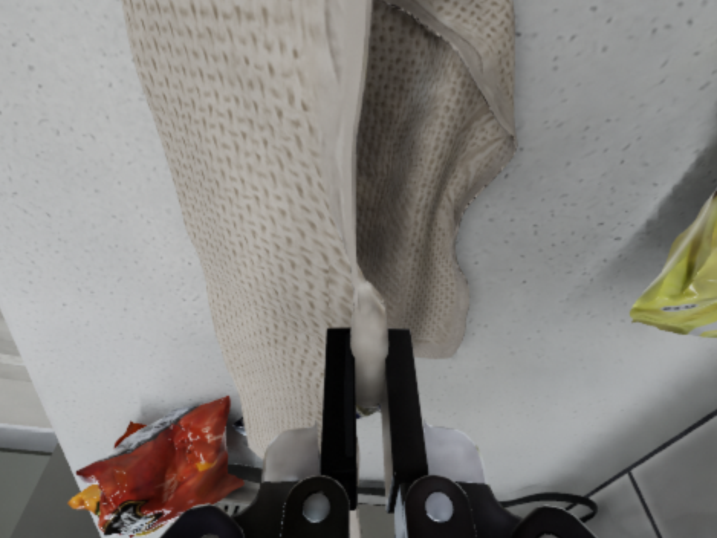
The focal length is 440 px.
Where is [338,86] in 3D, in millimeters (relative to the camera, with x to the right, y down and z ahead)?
(-4, -31, 76)

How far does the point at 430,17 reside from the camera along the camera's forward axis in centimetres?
19.3

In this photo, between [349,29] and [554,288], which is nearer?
[349,29]

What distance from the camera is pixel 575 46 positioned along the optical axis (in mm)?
209

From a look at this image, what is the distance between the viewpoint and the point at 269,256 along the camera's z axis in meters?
0.127

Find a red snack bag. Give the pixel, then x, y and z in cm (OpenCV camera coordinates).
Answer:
(150, 482), at (-17.6, 18.0, 35.9)

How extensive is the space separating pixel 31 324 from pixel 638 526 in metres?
0.626

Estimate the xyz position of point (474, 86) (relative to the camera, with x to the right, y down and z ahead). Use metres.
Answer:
(0.055, -0.087, 0.214)

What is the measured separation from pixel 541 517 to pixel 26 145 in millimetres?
284

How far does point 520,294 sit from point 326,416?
0.841ft

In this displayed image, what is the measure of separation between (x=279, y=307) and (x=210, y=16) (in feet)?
0.281

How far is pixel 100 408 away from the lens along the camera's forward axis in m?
0.405

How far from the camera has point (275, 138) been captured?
0.096 metres

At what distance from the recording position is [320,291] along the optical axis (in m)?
0.120

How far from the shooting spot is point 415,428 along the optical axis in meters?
0.090

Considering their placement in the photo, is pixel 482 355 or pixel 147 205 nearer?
pixel 147 205

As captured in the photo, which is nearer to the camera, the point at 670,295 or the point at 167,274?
the point at 670,295

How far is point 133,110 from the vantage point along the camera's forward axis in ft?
0.727
